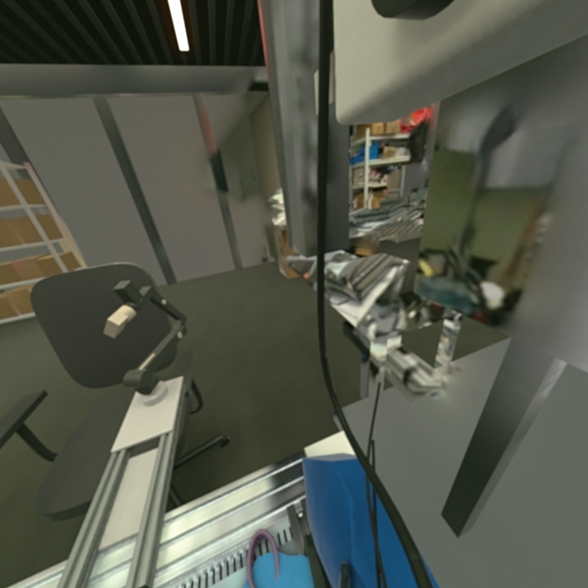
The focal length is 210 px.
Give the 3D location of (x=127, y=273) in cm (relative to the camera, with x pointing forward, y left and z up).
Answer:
(88.5, 73.6, 9.7)

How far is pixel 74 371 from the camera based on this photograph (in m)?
0.92

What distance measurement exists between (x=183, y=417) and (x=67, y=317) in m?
0.65

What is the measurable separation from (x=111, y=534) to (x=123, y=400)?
31.44 inches

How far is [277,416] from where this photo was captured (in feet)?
4.49

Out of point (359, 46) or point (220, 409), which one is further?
point (220, 409)

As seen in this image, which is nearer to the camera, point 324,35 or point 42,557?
point 324,35

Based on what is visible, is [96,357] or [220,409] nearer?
[96,357]

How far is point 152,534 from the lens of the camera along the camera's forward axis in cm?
37.0

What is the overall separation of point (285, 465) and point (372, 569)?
285mm

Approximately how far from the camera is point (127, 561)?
1.219 feet

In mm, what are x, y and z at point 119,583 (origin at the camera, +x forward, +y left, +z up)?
(347, 284, -465)

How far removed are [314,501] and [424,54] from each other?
1.506 ft

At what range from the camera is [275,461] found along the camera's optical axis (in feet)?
3.77

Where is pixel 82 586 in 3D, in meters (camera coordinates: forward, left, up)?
(0.339, 0.338, -0.462)

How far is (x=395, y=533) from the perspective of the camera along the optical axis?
26.3cm

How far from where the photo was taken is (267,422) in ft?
4.39

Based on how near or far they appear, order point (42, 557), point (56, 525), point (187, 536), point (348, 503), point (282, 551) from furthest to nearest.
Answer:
point (56, 525) > point (42, 557) > point (187, 536) > point (282, 551) > point (348, 503)

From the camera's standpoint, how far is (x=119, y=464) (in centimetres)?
47.1

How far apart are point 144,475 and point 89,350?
30.00 inches

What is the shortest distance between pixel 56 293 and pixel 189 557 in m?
1.03

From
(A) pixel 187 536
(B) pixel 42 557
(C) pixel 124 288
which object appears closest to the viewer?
(A) pixel 187 536

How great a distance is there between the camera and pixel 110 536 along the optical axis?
1.269 ft
